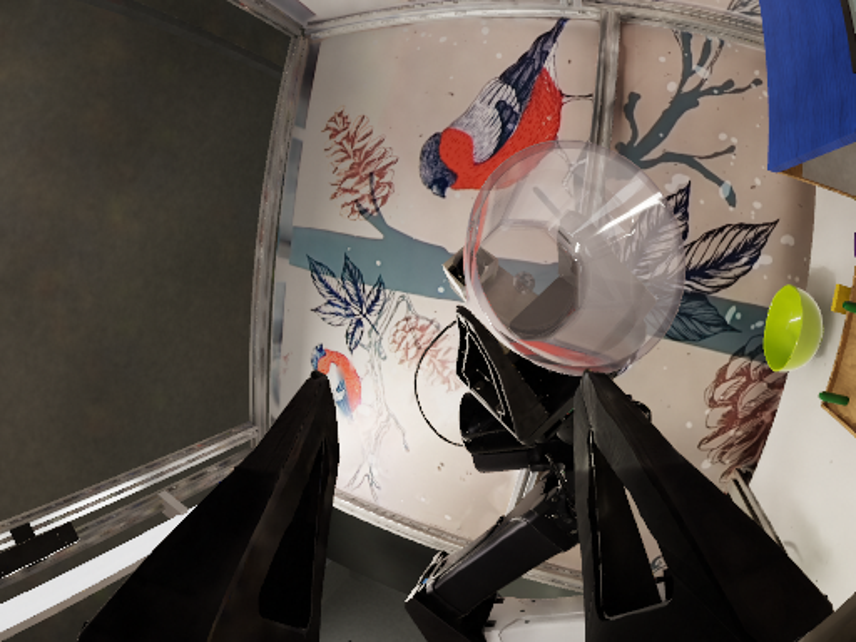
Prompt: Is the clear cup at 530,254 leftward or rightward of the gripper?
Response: right

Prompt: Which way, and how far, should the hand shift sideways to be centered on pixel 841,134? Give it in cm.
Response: right 27 cm

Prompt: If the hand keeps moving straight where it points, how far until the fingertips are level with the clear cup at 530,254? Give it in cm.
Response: 11 cm

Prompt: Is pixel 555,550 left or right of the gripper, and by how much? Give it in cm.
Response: right 11 cm

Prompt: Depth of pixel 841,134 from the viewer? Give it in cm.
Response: 15 cm

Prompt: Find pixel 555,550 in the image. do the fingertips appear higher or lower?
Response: higher

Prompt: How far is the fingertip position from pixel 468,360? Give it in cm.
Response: 13 cm

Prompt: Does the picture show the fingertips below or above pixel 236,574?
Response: above

